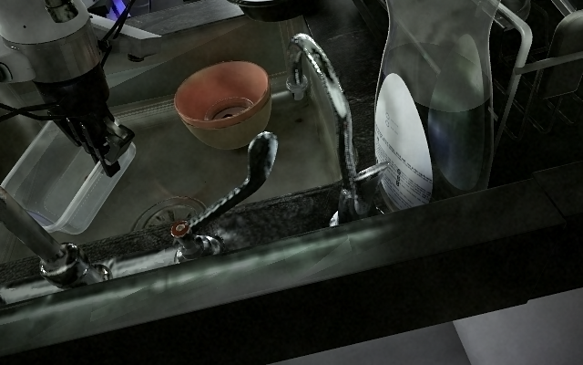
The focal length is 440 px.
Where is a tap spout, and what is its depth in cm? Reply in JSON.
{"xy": [46, 251], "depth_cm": 33.0}
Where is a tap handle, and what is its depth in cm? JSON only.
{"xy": [185, 231], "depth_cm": 34.3}
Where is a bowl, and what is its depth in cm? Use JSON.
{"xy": [185, 102], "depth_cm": 70.4}
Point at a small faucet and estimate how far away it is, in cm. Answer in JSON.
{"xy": [351, 195], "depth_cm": 35.2}
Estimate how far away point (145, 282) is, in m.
0.27
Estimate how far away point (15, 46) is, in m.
0.44
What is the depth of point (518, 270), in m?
0.28
